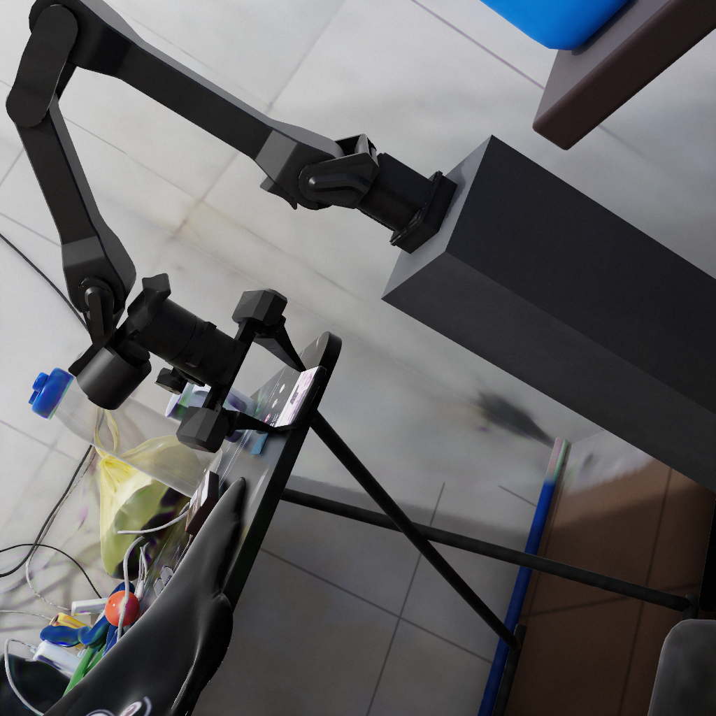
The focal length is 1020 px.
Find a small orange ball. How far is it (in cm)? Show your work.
Pixel: (113, 613)
Endpoints: (104, 608), (139, 608)
Size in the image = 139 - 104 = 35 px
Real size ≈ 4.4 cm
Distance from the camera = focal length * real size / size in the image = 1020 * 4.4 / 35 = 128.2 cm
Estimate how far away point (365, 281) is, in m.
1.70
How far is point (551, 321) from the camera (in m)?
0.96
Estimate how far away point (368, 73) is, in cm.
129.3
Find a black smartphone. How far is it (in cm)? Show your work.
Pixel: (296, 387)
Endpoints: (276, 429), (305, 370)
Size in the image = sqrt((305 - 276)^2 + (429 - 370)^2) = 66 px
Real size ≈ 7.3 cm
Distance from the camera = focal length * real size / size in the image = 1020 * 7.3 / 66 = 112.8 cm
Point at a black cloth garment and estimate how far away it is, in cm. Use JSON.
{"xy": [187, 626], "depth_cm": 102.2}
